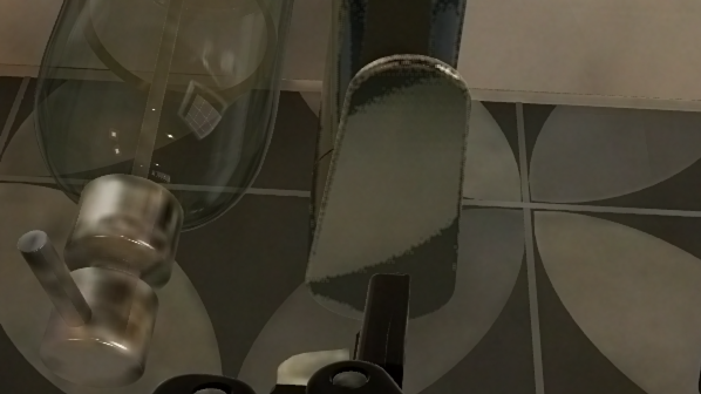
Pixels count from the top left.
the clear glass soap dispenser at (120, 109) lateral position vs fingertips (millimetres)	left: 109
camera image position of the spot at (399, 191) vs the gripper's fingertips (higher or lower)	higher
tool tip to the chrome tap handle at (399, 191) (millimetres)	71
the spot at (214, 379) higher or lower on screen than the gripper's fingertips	lower
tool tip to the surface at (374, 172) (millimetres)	70
